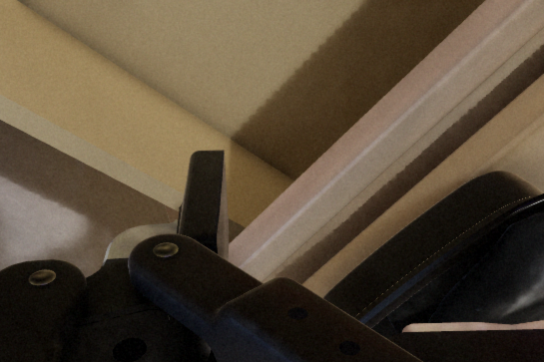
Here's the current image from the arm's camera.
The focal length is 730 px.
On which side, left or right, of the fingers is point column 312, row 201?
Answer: Left.
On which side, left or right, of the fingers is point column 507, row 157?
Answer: Right.
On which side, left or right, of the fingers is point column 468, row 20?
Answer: Right.
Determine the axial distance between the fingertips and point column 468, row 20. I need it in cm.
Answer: 16.8 centimeters.
